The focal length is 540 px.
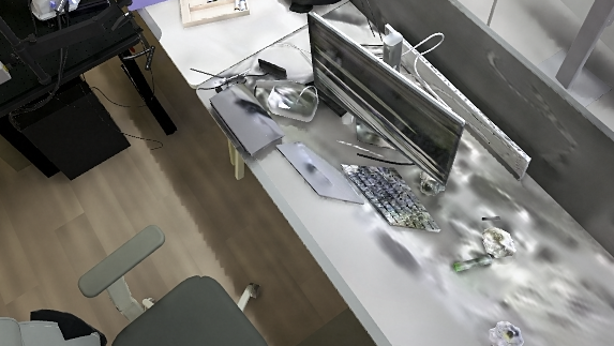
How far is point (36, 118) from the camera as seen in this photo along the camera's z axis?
243.0 cm

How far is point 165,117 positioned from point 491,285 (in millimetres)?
1919

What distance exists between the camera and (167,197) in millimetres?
2728

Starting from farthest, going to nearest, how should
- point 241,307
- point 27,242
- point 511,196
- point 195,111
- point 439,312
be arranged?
point 195,111
point 27,242
point 241,307
point 511,196
point 439,312

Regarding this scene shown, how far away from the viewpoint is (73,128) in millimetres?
2569

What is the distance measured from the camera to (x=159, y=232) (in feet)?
6.142

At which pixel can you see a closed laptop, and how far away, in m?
[250, 110], 1.993 m

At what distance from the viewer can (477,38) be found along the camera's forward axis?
168.3 centimetres

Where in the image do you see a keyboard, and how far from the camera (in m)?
[384,196], 1.820 m

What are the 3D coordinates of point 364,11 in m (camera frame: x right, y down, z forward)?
(0.230, -0.645, 2.140)

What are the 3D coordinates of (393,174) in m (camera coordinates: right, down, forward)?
(0.298, 0.004, 1.852)

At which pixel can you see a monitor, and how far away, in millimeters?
(430, 139), 1590 millimeters

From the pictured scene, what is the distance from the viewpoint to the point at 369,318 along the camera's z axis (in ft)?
5.419

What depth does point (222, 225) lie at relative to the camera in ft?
8.629

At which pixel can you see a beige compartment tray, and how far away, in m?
(195, 10), 2.326 m

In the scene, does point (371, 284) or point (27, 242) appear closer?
point (371, 284)

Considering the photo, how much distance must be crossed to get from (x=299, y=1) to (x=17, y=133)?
144.0 cm

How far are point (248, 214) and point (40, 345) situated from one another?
48.48 inches

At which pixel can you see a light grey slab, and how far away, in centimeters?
[317, 180], 187.6 centimeters

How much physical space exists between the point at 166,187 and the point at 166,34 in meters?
0.824

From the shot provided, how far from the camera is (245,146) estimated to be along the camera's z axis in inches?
75.71

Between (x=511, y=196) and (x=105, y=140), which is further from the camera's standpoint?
(x=105, y=140)
